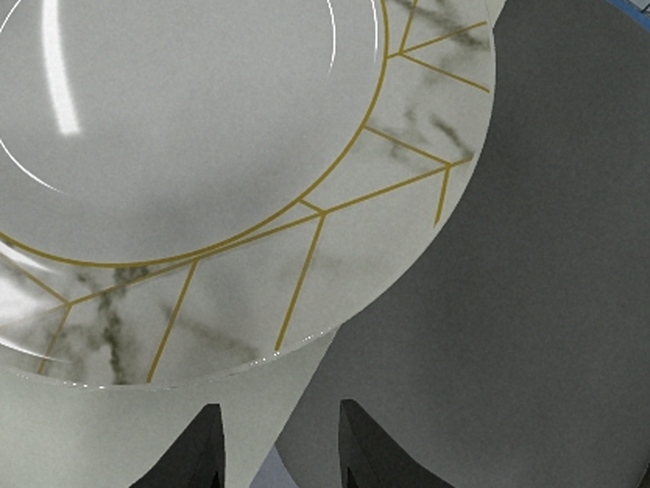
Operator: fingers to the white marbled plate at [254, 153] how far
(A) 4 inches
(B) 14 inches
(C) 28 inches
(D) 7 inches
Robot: A
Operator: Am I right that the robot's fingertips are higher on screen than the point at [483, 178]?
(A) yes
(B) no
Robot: B
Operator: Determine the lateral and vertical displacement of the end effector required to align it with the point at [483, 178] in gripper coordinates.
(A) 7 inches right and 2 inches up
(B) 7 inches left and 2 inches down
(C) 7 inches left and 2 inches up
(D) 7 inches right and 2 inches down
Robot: D
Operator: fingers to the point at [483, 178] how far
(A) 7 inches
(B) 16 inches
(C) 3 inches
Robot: B
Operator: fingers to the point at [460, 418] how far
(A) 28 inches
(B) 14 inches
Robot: B
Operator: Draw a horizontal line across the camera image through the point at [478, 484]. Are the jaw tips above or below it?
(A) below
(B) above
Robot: B
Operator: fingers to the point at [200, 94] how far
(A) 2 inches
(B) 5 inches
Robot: B
